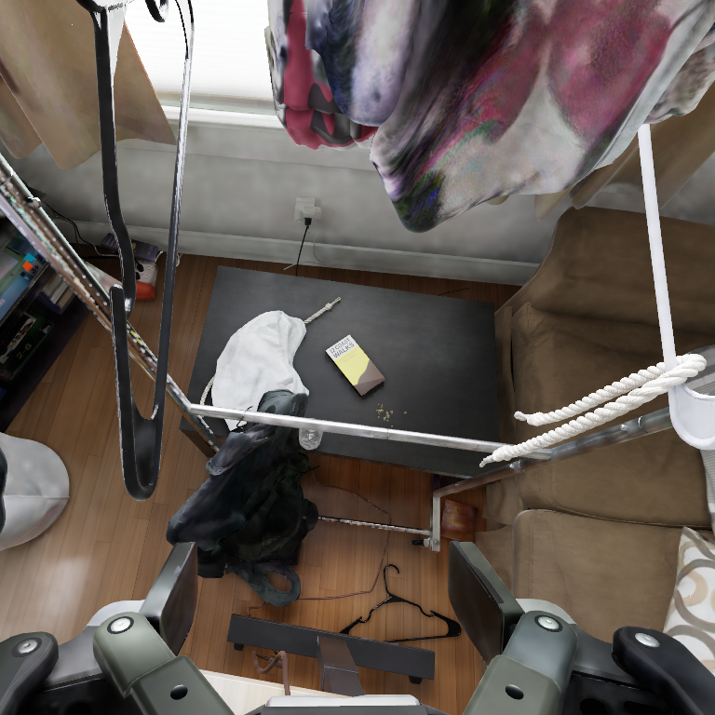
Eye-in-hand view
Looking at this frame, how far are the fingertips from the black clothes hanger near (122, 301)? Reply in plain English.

Distance is 13.9cm.

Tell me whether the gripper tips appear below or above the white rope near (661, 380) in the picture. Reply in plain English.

In the picture, the gripper tips are below the white rope near (661, 380).

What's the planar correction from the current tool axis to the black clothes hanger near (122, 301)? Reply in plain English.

Shift 9.1cm left and 9.2cm up.

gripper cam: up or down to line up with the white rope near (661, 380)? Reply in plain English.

The gripper should go up.

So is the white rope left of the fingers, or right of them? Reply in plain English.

The answer is right.

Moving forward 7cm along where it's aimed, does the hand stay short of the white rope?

Yes.

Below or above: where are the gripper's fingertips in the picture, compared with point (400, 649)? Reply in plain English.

In the picture, the gripper's fingertips are above point (400, 649).

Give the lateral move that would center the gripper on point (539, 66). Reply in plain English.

Roughly 7.9cm right for point (539, 66).

